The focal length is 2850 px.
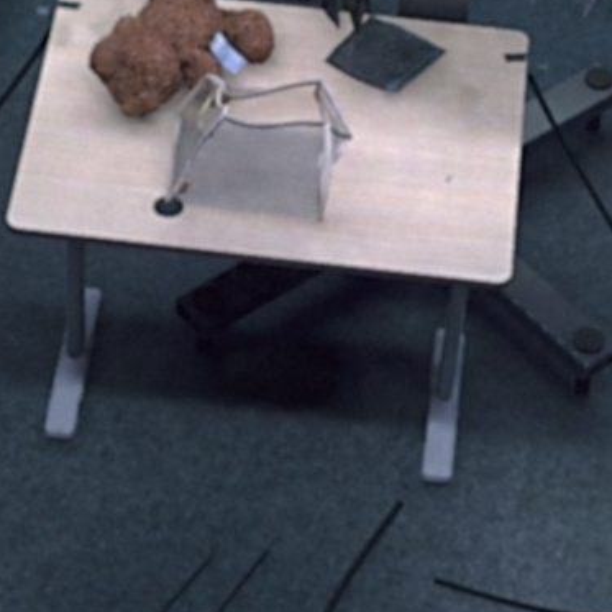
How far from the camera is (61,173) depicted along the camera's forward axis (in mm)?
4547

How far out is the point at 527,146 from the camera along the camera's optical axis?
5.356 m

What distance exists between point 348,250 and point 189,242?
25.0 cm

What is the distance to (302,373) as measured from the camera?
5105 mm

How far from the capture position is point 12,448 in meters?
4.943

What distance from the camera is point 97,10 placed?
4822 mm

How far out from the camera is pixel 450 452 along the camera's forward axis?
16.253 feet

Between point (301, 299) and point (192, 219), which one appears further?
point (301, 299)

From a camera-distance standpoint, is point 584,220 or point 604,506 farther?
point 584,220

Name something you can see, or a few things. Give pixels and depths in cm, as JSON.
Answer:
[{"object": "grey folded cloth", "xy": [392, 59], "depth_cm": 477.1}, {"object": "brown teddy bear", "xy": [145, 41], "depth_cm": 458.5}]

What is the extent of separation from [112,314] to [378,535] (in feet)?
2.263

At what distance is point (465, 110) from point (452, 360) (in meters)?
0.482

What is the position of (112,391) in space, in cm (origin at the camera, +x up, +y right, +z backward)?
(-15.1, -34.3, -504.8)

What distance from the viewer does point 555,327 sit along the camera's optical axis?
5029mm

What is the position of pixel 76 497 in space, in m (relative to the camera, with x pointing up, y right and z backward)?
(-0.329, -0.393, -4.877)

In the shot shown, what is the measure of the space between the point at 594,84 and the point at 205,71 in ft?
3.553

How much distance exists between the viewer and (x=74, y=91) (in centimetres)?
468.1
